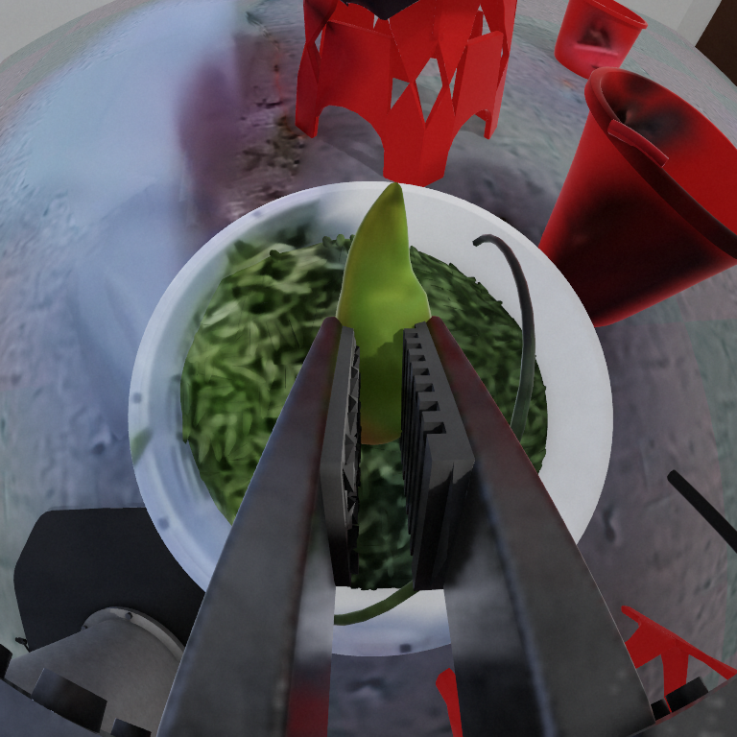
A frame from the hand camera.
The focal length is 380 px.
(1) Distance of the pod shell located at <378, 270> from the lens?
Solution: 59 millimeters
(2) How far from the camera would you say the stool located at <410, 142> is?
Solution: 561 millimeters
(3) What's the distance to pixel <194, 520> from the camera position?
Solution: 265 millimeters
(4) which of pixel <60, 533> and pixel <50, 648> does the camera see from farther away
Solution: pixel <60, 533>
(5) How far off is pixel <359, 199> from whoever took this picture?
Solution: 337 millimeters
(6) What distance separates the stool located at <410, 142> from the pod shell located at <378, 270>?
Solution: 624 millimeters
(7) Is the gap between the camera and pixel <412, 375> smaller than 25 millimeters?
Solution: nope
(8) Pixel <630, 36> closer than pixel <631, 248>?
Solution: nope
